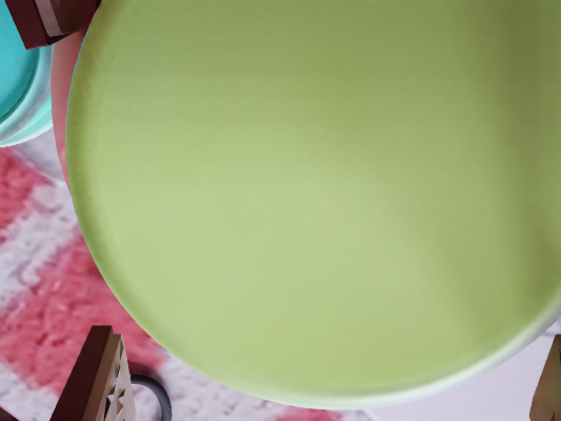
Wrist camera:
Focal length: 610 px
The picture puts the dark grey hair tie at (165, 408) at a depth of 25.7 centimeters.
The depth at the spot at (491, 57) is 8.3 centimeters.
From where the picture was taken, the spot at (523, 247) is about 9.2 centimeters away.
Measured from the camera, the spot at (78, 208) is 8.9 centimeters away.
